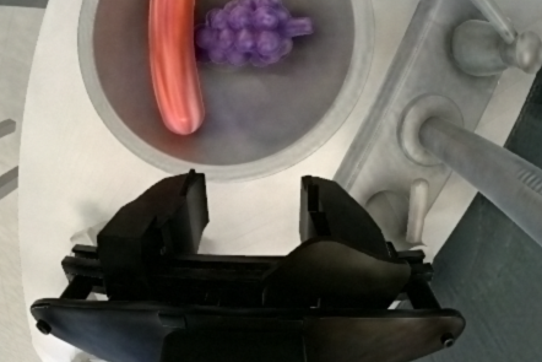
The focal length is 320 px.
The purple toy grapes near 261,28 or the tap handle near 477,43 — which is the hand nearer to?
the purple toy grapes
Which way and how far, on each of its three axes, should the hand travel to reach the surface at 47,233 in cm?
16.1 centimeters left, then 6.3 centimeters down, then 5.7 centimeters forward
